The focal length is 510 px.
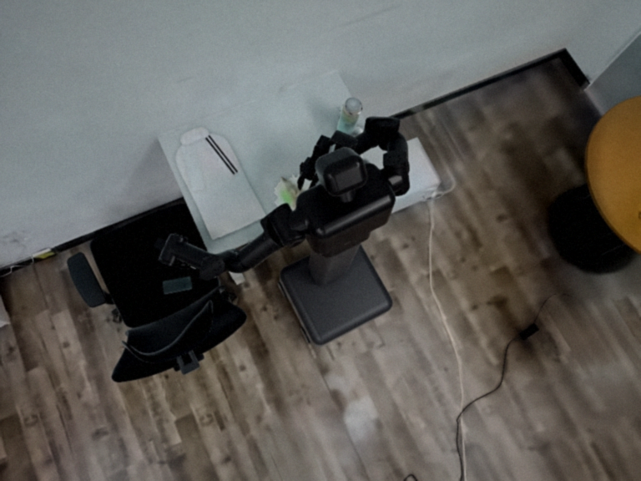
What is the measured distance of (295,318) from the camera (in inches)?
111.35

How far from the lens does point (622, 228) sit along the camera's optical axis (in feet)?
7.704

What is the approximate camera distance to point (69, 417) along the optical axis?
8.489 feet

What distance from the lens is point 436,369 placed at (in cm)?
280.3

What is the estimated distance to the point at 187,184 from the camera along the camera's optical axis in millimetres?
2197

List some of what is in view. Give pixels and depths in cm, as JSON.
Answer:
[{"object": "white cloth", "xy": [204, 156], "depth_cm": 223.4}, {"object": "black rounded slab", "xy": [181, 283], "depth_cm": 236.1}]

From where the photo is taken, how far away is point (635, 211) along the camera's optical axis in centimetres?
238.0

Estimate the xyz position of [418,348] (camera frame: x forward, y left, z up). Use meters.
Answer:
(2.830, -0.548, -0.603)

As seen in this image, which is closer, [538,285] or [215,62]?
[215,62]

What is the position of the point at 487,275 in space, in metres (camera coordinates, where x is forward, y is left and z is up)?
(2.992, -0.983, -0.204)

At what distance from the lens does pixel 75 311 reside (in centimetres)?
274.8

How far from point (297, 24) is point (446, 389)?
199.5cm

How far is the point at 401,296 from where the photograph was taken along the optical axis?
2.912m

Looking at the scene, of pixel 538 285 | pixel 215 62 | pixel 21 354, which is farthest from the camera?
pixel 538 285

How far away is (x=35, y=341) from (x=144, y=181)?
104.2 centimetres

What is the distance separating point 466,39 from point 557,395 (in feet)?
6.613

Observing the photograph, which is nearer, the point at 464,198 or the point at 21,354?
the point at 21,354

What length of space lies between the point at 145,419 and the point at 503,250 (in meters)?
2.222
